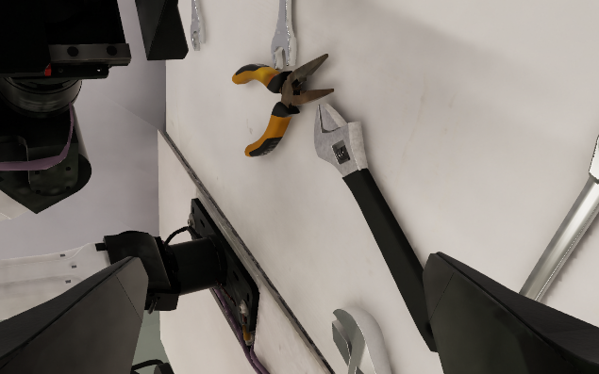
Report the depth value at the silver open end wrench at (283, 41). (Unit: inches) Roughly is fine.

Roughly 17 inches.

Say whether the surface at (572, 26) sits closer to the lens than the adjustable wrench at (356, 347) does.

yes

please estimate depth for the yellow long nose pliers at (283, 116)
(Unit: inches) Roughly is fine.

About 18 inches.

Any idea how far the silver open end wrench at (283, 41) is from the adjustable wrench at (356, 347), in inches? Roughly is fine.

Best guess: 10 inches.

